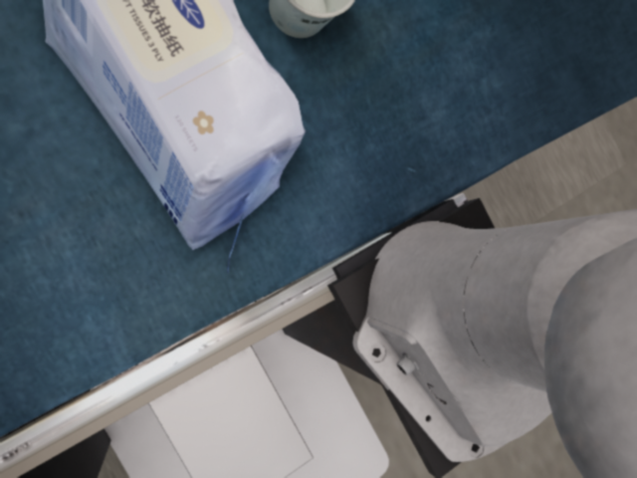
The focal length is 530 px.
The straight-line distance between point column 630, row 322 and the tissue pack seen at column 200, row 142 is 12.6 inches.
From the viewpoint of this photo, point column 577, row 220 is 11.7 inches away.
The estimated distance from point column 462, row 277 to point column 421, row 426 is 7.4 inches.
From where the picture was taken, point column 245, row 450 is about 18.7 inches away.
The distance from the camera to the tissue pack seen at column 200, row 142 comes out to 15.5 inches.
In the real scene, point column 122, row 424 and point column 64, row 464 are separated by 10.9 inches, point to point.
